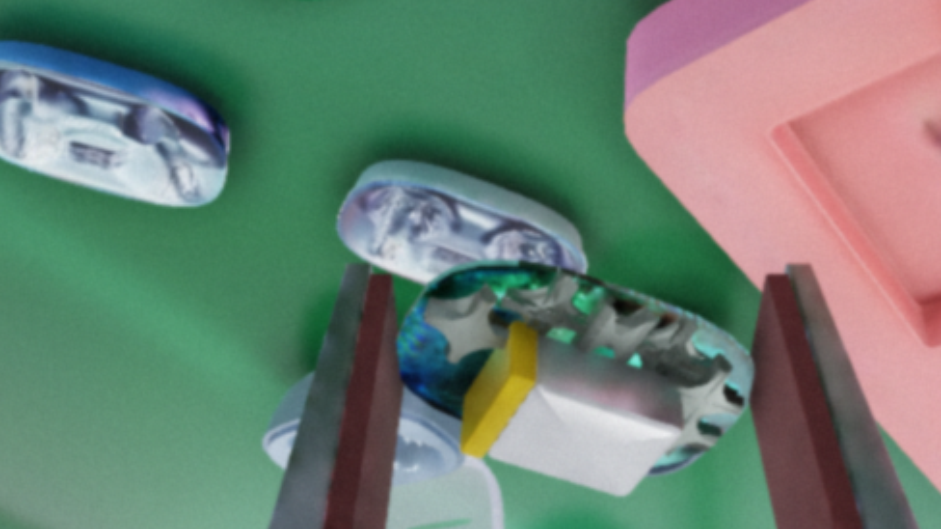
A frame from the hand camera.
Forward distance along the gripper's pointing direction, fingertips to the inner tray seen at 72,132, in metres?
0.079 metres
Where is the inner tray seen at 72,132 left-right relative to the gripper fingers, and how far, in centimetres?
left by 10.8 centimetres
